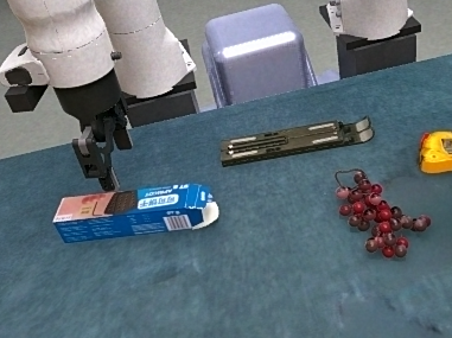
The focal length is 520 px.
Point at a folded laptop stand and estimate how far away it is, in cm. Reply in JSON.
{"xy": [305, 140], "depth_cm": 87.0}
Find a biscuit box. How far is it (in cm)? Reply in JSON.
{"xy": [113, 208], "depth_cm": 76.5}
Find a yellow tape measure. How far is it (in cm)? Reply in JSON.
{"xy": [443, 145], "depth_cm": 79.3}
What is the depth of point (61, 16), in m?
0.545
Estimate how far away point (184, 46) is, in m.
1.207
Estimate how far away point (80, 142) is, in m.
0.614
